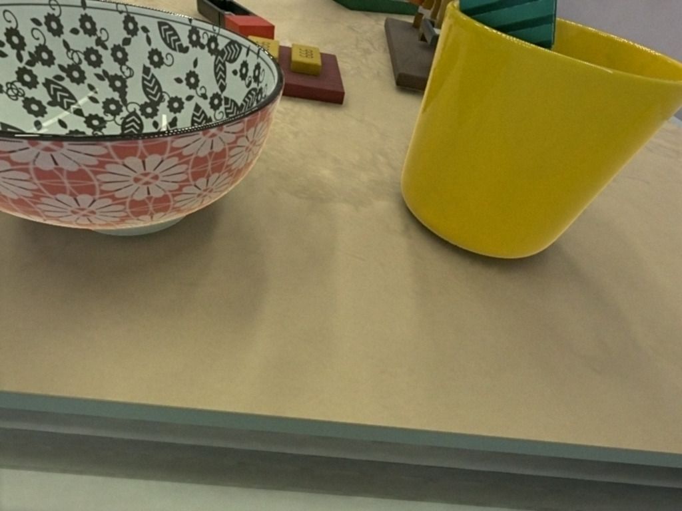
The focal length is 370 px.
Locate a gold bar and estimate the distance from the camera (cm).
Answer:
[300,53], 28.3 cm

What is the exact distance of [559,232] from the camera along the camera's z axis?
16.4cm

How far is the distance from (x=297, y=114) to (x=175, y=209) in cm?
15.9

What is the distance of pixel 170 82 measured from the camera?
17.3 centimetres

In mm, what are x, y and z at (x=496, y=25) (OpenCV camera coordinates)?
(55, -81, 132)

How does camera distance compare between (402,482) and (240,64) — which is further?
(240,64)

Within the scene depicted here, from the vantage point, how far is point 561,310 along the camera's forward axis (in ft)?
0.53

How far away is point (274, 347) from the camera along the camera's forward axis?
0.12 metres

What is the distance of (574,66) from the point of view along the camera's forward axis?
0.11m

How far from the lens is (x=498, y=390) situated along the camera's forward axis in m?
0.13

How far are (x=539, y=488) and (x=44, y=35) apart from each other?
26.2 centimetres

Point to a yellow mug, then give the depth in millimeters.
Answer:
[469,150], 142 millimeters

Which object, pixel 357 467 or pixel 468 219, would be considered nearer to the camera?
pixel 357 467

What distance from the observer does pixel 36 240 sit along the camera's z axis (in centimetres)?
13.6

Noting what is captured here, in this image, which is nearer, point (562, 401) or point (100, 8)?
point (562, 401)

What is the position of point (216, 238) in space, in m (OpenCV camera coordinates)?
(-0.052, -0.007, 0.154)

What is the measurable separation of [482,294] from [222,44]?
15.5cm

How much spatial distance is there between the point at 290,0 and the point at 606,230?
48.3 centimetres

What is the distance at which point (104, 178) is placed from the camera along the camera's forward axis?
0.305ft
